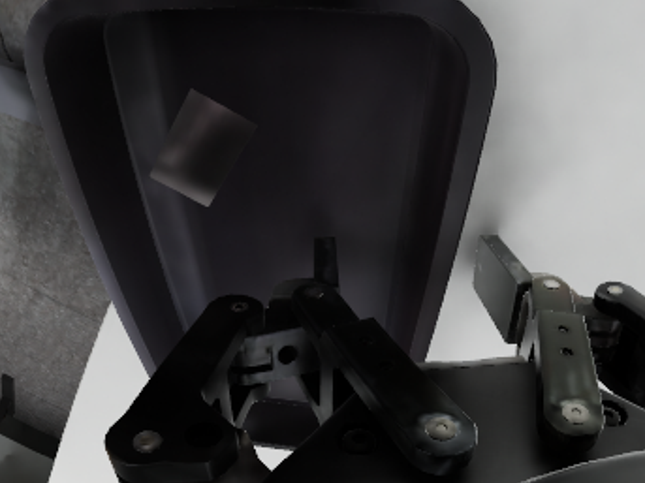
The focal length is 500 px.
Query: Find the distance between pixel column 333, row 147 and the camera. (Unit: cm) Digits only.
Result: 14.9
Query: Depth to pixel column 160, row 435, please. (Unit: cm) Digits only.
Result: 7.9
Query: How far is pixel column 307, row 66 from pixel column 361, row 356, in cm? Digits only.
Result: 8.0
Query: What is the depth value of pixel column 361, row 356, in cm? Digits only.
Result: 9.5
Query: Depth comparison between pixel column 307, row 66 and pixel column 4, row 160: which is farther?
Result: pixel column 4, row 160
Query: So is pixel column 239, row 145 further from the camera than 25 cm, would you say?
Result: no
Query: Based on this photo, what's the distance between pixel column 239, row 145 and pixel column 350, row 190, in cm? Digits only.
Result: 3.8
